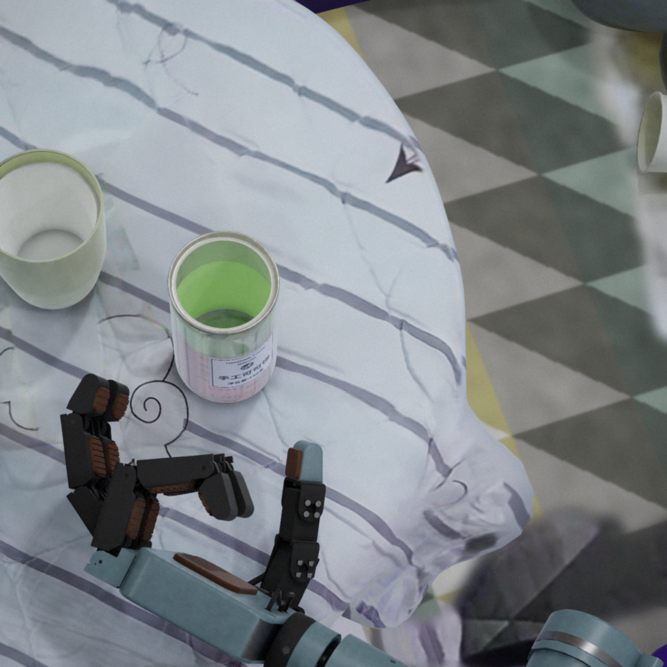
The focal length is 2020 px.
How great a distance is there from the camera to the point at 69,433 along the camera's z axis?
4.071ft

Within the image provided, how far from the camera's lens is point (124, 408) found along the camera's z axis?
1.280 meters

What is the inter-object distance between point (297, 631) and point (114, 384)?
208 mm

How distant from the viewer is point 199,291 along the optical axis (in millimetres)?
1347

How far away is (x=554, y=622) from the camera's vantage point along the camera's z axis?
117.3cm

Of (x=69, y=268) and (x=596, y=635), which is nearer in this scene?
(x=596, y=635)

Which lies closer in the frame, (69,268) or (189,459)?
(189,459)

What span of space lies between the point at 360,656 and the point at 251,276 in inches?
11.26

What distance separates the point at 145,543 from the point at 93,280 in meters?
0.227

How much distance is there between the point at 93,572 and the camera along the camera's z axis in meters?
1.170

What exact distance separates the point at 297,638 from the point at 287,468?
138mm

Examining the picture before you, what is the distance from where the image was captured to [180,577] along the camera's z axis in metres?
1.151

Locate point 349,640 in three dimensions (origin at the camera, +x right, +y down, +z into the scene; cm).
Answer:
(0.9, 17.7, 116.8)

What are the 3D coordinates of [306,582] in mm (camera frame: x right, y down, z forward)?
(-17, 155, 1260)

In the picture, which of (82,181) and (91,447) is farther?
(82,181)

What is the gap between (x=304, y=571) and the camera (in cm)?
125.8

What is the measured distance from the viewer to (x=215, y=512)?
116.2cm

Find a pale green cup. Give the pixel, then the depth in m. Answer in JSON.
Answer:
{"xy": [83, 265], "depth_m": 1.318}
